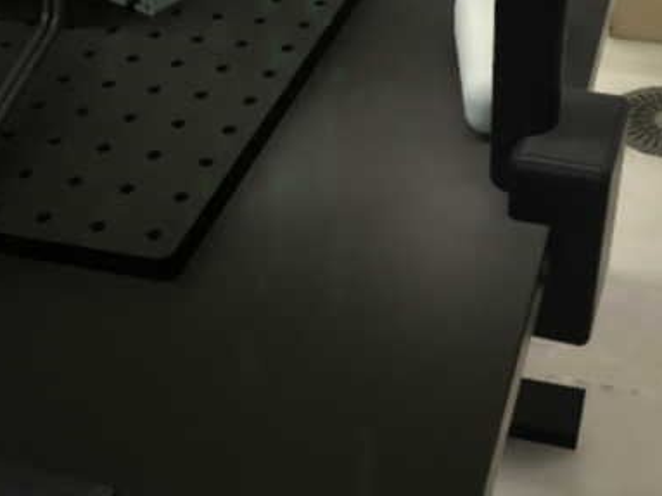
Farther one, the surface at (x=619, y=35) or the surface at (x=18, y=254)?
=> surface at (x=619, y=35)
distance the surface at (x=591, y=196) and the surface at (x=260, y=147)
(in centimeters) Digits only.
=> 15.6
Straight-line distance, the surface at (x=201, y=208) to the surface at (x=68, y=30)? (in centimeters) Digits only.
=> 18.9
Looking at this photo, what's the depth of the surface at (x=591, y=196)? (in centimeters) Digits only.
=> 37.2
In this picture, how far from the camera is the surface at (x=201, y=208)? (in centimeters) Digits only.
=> 39.8
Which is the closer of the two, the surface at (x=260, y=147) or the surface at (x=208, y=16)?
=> surface at (x=260, y=147)
